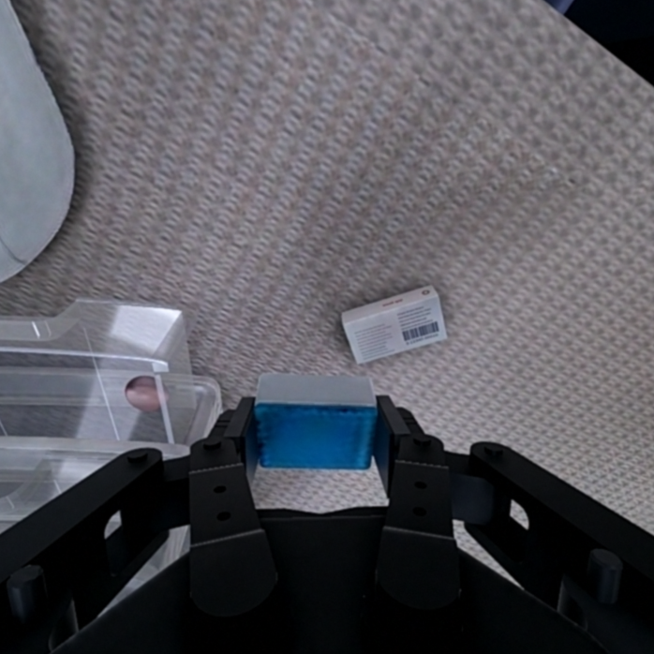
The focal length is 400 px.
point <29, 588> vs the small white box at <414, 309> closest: Point <29, 588>.
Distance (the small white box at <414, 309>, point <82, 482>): 17.6 cm.
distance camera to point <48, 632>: 6.3 cm.
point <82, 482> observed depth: 9.2 cm.
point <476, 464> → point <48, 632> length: 9.6 cm.
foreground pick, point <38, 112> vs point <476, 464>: Point <476, 464>.
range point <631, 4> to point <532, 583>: 47.9 cm.
